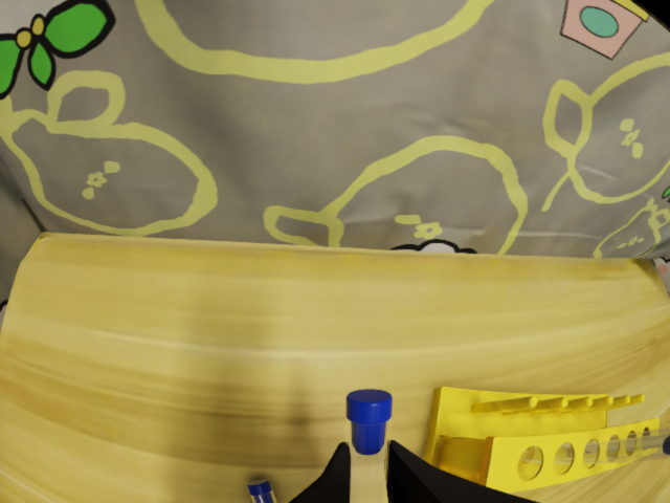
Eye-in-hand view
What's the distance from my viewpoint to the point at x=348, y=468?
I'd estimate 6.7 cm.
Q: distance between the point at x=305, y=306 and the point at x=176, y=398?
Straight line: 12.6 cm.
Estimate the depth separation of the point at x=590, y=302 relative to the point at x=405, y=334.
That's about 4.5 cm.
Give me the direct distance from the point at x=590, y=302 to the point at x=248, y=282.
About 40.0 cm.
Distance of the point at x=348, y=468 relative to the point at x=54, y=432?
Somewhere around 26.9 cm.
